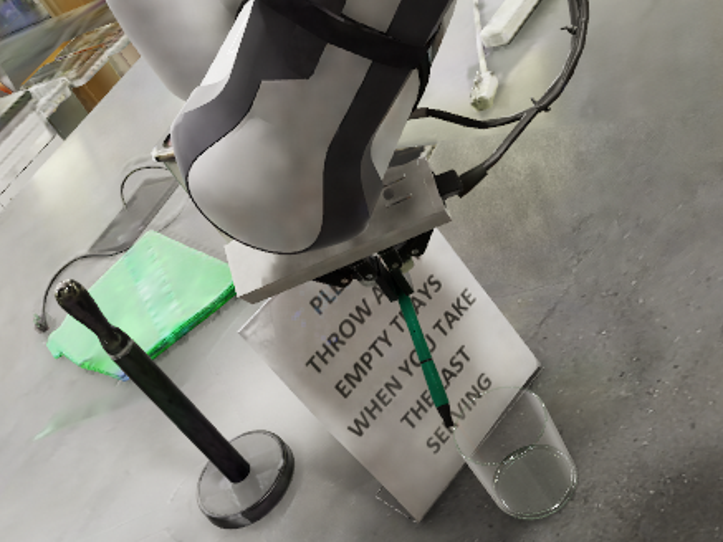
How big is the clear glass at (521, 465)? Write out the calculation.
Actual span ≈ 11.6 cm
Opposite edges: (483, 393), (548, 515)
Span in the image = sqrt((548 - 483)^2 + (515 - 393)^2) = 138 px
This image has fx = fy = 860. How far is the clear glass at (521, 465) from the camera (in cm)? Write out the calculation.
Distance = focal length * actual span / span in the image = 860 * 11.6 / 138 = 72.3 cm
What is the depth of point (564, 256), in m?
0.94
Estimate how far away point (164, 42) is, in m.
0.44
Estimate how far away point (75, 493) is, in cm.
111.7
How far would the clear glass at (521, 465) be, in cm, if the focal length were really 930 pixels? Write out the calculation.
Distance = focal length * actual span / span in the image = 930 * 11.6 / 138 = 78.2 cm
